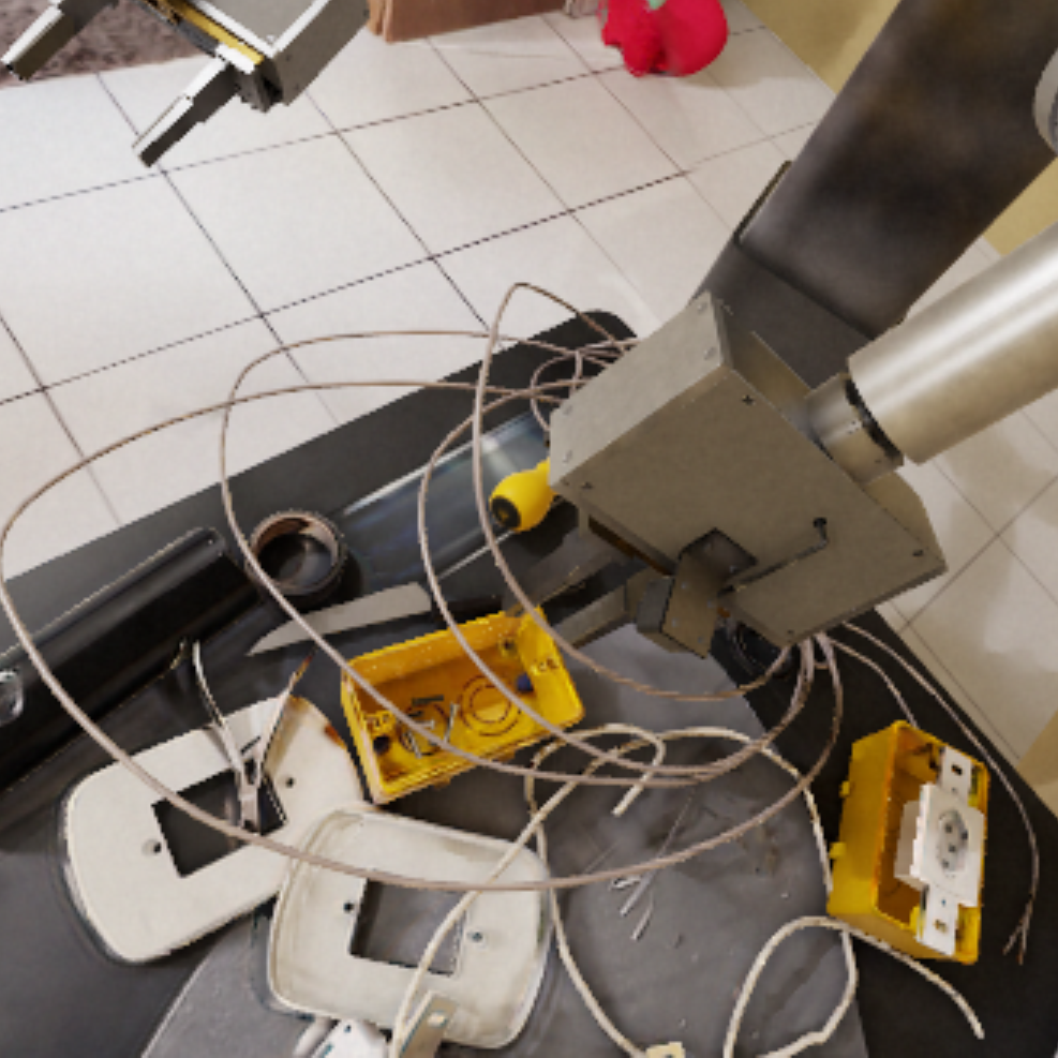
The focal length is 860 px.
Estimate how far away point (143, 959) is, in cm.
36.0
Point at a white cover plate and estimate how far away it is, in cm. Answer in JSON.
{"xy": [114, 895], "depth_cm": 36.6}
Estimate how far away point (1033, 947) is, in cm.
49.6
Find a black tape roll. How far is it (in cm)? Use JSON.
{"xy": [313, 590], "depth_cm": 44.6}
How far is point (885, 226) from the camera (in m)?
0.636
